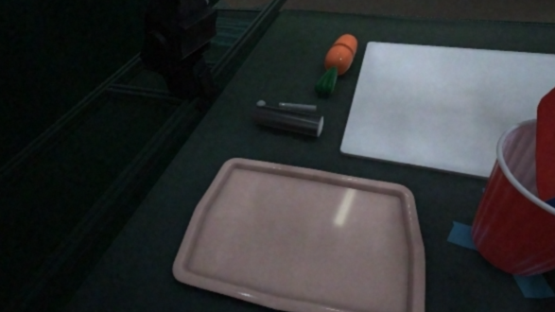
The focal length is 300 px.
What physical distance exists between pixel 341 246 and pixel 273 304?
0.276ft

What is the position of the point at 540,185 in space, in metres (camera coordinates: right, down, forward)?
(0.204, 0.023, 0.233)

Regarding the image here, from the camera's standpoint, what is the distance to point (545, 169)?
0.750 feet

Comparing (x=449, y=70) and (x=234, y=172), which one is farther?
(x=449, y=70)

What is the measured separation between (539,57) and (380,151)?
332 millimetres

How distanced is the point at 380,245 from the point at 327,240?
0.050 meters

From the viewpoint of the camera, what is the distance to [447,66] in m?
0.469

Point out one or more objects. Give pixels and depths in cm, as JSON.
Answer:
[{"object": "pink tray", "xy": [367, 252], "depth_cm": 28.3}, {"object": "dark grey cylinder", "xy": [267, 112], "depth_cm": 40.3}, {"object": "orange toy carrot", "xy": [341, 49], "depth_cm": 46.9}]

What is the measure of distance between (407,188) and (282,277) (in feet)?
0.530

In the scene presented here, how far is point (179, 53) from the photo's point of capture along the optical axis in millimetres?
371

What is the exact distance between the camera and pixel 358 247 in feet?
0.944

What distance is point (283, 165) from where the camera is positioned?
0.356m

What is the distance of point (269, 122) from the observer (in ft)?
1.327

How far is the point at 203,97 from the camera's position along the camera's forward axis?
456 millimetres

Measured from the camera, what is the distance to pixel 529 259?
0.232 metres

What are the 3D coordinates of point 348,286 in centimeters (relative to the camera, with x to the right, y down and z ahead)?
(6.3, 11.5, 26.5)

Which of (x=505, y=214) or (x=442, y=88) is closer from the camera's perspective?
(x=505, y=214)

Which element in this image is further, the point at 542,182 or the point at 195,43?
the point at 195,43
